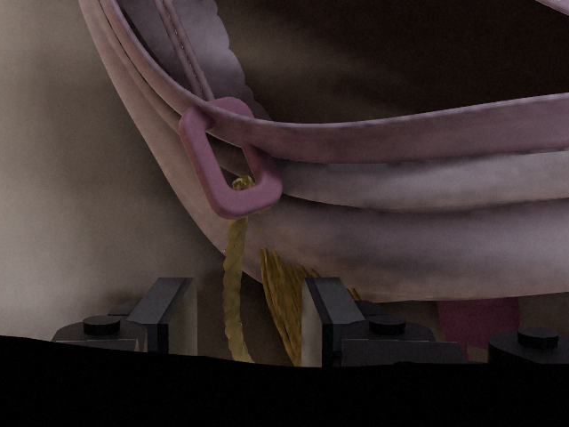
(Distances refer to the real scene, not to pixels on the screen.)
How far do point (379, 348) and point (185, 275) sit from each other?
10.6 centimetres

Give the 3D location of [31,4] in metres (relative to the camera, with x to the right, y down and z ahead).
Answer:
(-0.073, -0.060, 0.216)

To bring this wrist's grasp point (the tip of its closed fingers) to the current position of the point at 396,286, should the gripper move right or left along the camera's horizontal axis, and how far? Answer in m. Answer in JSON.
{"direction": "right", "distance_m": 0.029}

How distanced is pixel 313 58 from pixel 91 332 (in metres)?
0.137

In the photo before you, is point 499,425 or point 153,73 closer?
point 499,425

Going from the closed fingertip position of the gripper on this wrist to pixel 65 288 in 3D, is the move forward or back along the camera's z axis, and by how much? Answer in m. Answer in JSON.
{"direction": "forward", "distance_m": 0.033}

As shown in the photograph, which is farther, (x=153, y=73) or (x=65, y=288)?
(x=65, y=288)

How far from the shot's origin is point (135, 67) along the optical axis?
0.134m

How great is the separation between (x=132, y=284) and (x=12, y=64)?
0.074m

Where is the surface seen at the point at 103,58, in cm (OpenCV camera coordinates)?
(-4.0, -3.4, 16.7)

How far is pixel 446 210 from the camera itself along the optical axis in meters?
0.145

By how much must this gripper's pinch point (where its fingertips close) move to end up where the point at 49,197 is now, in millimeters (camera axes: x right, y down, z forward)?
(-51, -27, 45)

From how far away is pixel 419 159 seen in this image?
0.123 metres

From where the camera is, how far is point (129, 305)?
0.447ft

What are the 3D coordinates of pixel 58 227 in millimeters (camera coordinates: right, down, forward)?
(-54, 3, 181)

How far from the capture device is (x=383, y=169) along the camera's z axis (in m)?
0.124

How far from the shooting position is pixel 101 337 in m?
0.098

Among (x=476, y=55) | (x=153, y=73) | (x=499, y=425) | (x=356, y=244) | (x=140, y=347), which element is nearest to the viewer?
(x=499, y=425)

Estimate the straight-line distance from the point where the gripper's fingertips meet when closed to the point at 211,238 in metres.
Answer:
0.040

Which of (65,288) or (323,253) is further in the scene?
(65,288)

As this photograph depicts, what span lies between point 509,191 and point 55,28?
0.143m

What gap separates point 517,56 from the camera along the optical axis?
0.227 metres

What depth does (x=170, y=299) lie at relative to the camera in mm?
124

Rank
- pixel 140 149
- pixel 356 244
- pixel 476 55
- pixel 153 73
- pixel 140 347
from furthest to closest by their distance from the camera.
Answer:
pixel 476 55 > pixel 140 149 > pixel 356 244 > pixel 153 73 > pixel 140 347

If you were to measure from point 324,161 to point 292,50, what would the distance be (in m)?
0.101

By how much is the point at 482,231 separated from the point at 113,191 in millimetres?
91

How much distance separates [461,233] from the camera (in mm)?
145
